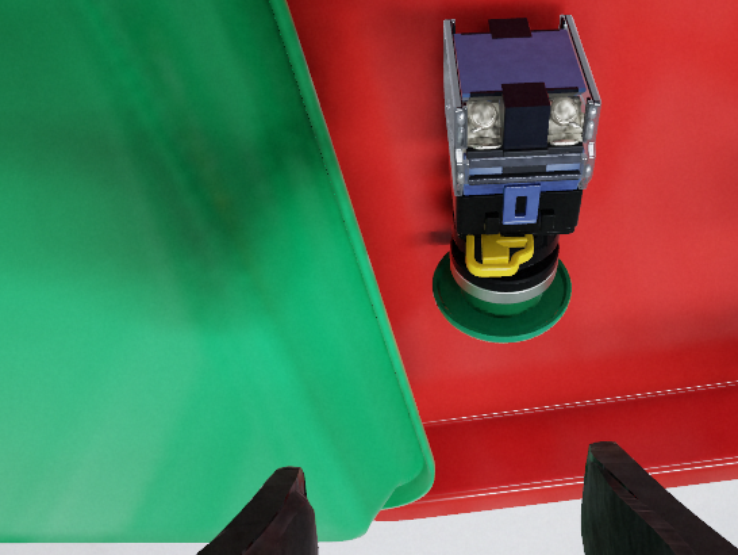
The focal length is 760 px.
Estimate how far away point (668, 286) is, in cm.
24.4
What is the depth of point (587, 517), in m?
0.111
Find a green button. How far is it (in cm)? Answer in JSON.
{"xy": [498, 103], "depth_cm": 14.9}
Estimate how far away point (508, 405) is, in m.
0.291
